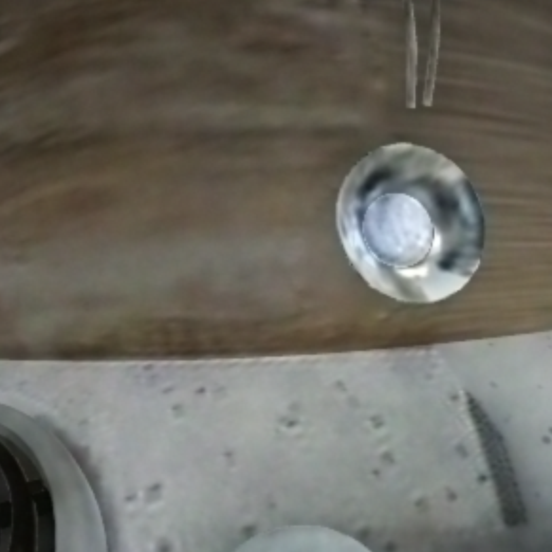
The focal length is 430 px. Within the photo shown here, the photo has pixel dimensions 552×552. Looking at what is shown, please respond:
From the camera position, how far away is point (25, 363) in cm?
16.1

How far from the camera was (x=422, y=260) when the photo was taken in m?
0.105

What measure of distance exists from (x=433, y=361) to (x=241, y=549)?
0.382 feet

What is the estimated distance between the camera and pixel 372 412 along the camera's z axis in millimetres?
139

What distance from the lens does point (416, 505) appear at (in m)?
0.105

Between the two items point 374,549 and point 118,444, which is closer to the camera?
point 374,549

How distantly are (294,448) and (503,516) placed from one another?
68mm

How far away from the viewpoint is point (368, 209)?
4.11 inches

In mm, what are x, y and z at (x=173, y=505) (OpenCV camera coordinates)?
(-30, 65, 107)

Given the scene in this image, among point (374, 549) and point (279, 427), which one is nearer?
point (374, 549)

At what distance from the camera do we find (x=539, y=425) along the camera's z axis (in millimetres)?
126

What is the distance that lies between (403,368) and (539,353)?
6.7cm

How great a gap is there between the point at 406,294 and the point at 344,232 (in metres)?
0.021

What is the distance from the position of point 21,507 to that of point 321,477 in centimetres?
8.5

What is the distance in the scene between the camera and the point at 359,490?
0.111 metres

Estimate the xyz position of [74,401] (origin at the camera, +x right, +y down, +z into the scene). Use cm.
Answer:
(-7.6, 4.6, 14.3)

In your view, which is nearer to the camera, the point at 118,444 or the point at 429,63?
the point at 429,63

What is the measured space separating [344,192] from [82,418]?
0.117 metres

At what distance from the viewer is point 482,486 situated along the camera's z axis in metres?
0.107

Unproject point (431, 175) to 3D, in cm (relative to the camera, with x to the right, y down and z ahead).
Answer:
(3.9, -2.6, 10.2)

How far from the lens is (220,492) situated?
11.2cm
